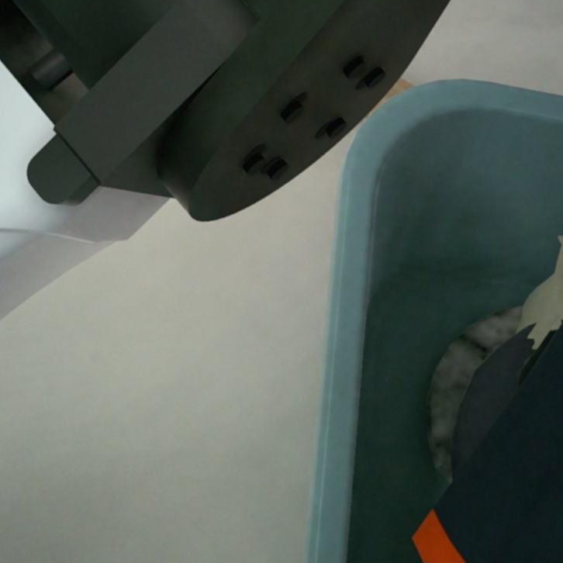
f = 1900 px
Looking at this photo, what's the depth of the surface at <226, 291> in mm?
I'd estimate 670 millimeters.
Find the depth of the surface at <236, 134>. Use mm.
The surface at <236, 134> sits about 358 millimeters away.
Can you tell how far the surface at <538, 274> is from the camera in mm?
Estimated at 688 millimeters.
